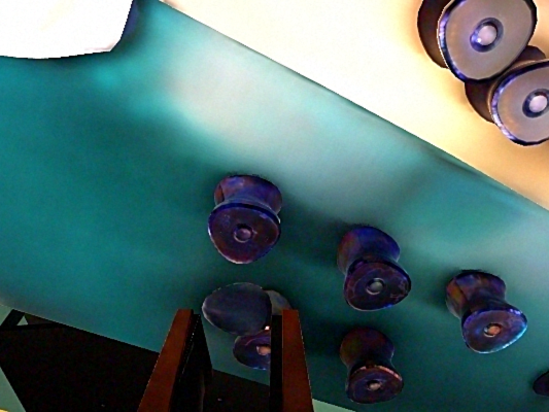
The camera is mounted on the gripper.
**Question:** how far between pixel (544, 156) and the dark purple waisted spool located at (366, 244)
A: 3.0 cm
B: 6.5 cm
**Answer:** B

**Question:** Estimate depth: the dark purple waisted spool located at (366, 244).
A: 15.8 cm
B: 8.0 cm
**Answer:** A

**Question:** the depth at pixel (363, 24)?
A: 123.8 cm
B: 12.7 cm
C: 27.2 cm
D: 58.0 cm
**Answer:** B

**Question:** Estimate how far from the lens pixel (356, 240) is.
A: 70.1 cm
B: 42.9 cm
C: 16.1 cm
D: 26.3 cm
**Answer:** C

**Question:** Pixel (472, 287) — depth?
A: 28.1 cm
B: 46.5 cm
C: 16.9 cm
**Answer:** C

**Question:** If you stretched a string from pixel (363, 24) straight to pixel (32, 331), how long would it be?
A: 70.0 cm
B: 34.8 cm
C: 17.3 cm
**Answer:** A

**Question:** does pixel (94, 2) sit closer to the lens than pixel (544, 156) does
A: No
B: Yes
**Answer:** B

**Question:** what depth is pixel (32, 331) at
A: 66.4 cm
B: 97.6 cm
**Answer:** A

